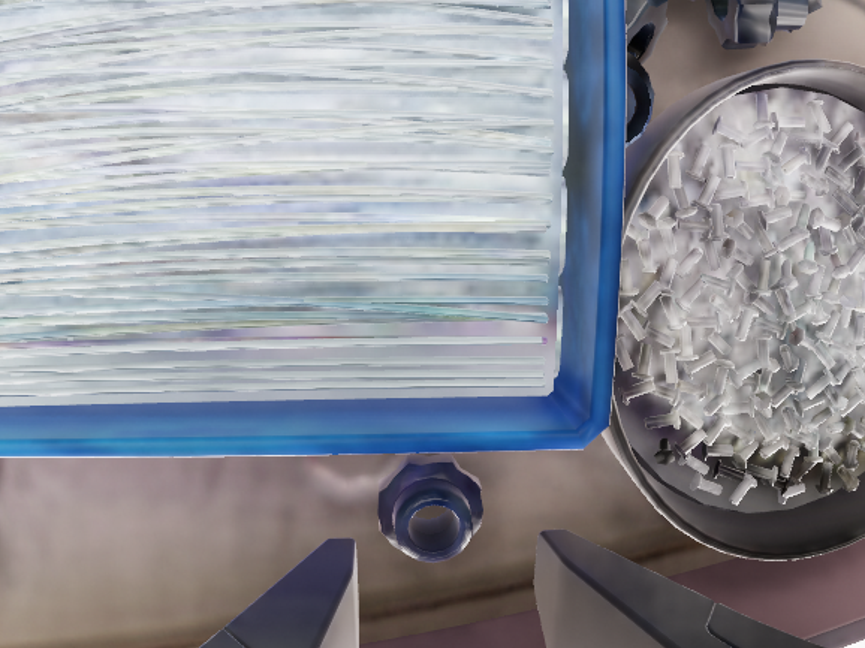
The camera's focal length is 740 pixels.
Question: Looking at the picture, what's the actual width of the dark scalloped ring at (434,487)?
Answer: 18 millimeters

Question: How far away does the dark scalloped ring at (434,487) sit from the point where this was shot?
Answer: 120 millimeters

